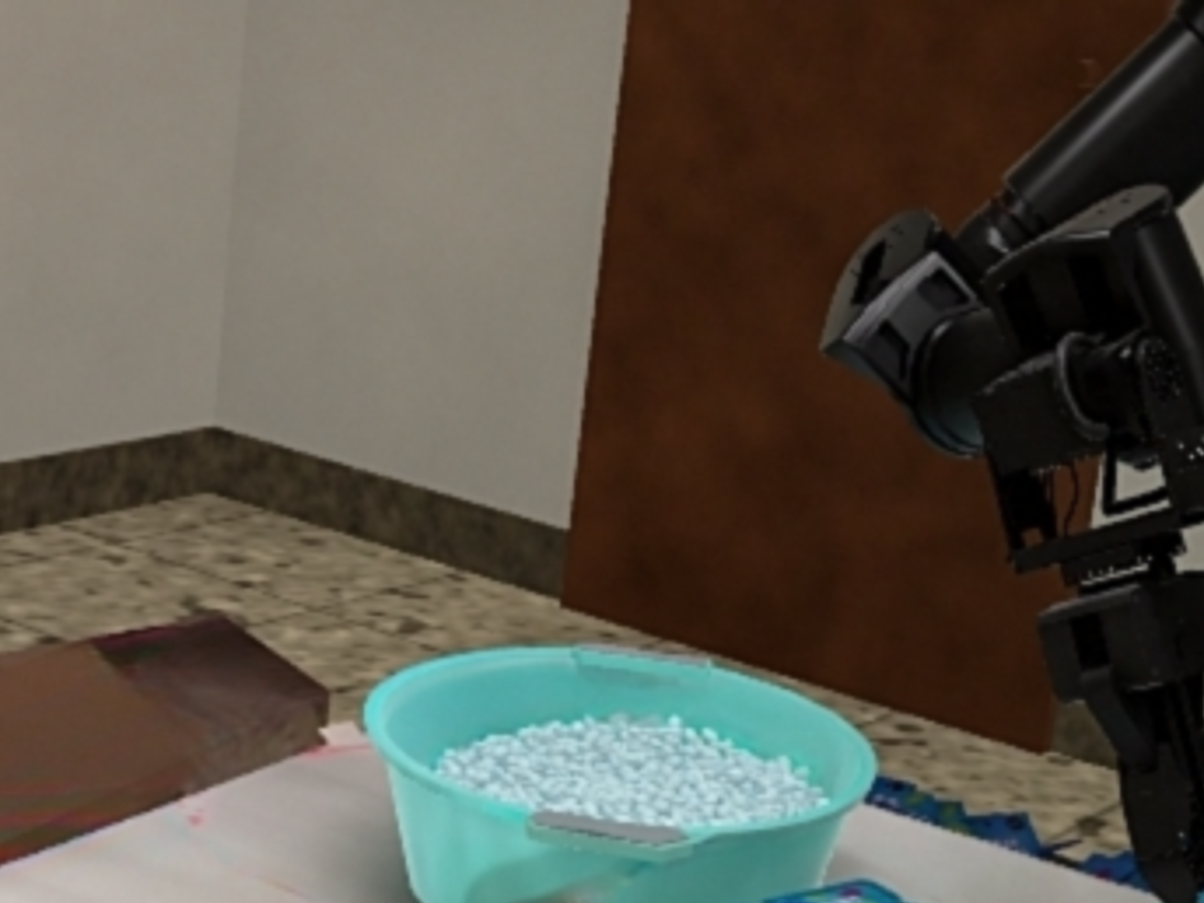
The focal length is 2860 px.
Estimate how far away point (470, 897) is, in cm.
168.9
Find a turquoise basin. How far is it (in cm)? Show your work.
Location: (642, 876)
Endpoints: (396, 808), (857, 808)
Apparent size = 857 - 396 = 461 px
True size: about 27.5 cm
Distance = focal length * true size / apparent size = 2860 * 27.5 / 461 = 170.6 cm
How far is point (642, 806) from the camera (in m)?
1.799
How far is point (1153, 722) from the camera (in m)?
1.351
